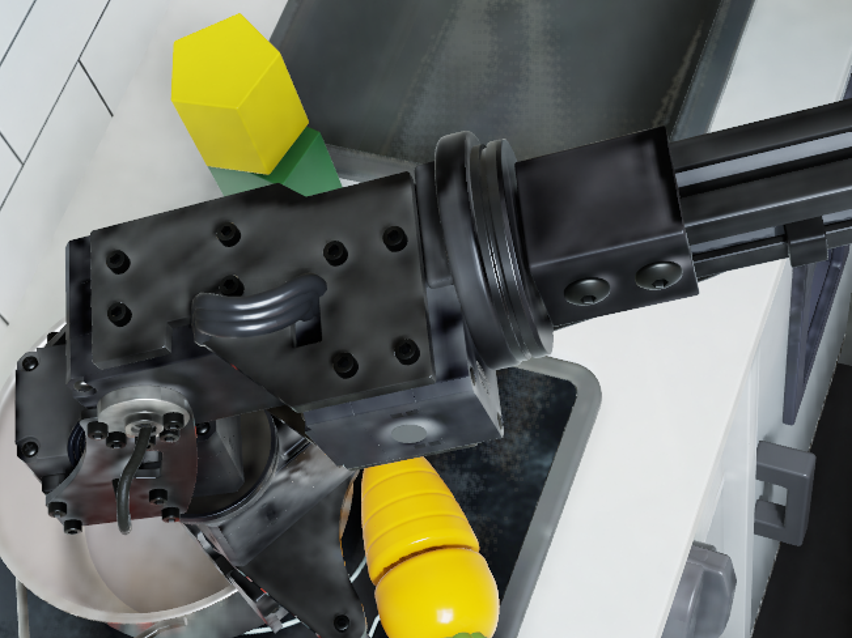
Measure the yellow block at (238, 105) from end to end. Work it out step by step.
Real size ≈ 5.4 cm
Endpoints: (204, 27), (268, 174)
Size in pixels = √((268 - 204)² + (174 - 27)²) = 160 px
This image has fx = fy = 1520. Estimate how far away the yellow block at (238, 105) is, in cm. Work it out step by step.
Distance from the camera = focal length · real size / size in pixels = 1520 · 5.4 / 160 = 51.3 cm
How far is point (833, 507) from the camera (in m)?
1.062
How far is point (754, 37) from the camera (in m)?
0.562
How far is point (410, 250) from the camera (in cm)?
28.6
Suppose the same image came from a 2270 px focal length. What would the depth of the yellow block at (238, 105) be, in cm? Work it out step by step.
Distance from the camera = focal length · real size / size in pixels = 2270 · 5.4 / 160 = 76.6 cm
